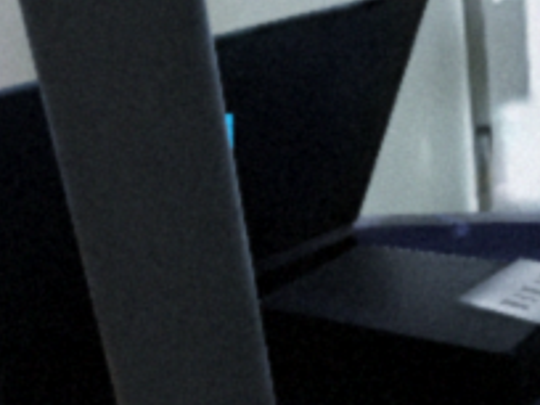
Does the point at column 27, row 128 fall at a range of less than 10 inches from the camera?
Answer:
no
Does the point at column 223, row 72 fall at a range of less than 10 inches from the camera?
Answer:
no
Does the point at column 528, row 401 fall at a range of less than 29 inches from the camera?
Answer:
yes
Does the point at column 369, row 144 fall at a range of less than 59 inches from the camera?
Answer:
yes
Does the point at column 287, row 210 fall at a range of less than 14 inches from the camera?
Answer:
no
